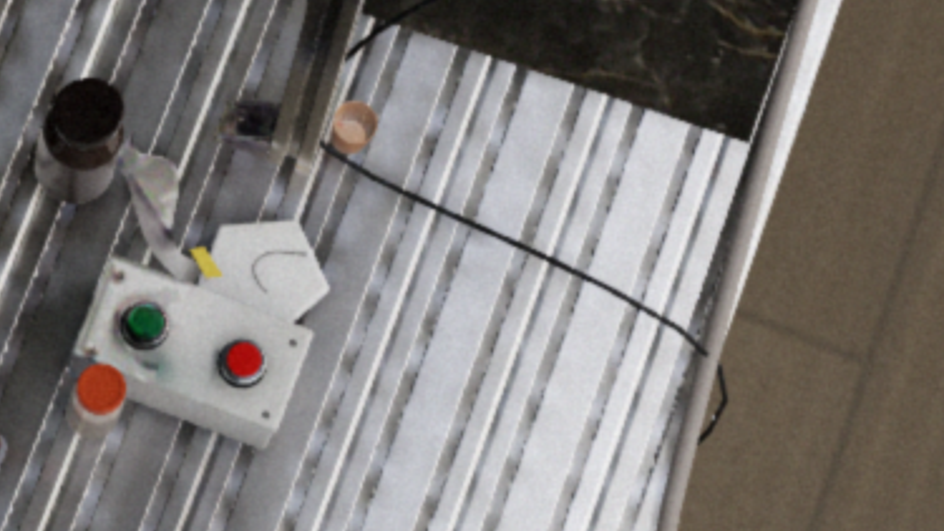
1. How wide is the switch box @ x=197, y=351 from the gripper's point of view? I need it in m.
0.08 m
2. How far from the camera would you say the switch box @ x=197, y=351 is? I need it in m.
2.53 m
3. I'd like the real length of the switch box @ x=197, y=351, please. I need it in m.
0.14 m
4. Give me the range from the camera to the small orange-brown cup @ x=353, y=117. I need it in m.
2.64 m
